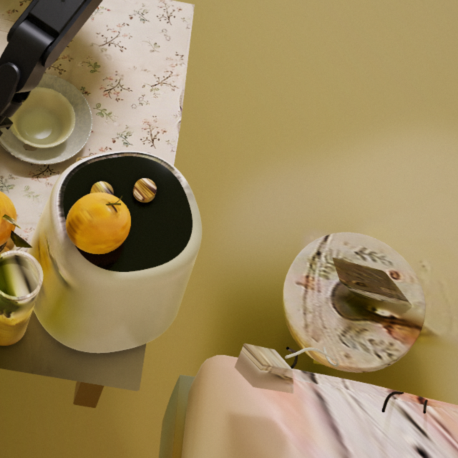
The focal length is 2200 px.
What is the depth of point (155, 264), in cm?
326.3
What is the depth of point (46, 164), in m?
3.582
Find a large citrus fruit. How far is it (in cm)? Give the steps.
Location: (111, 227)
Endpoints: (66, 223), (130, 223)
Size in the image = 130 - 66 = 64 px
True size ~ 9.5 cm
Depth = focal length * true size / size in the image = 2200 * 9.5 / 64 = 326.6 cm
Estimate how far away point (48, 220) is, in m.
3.302
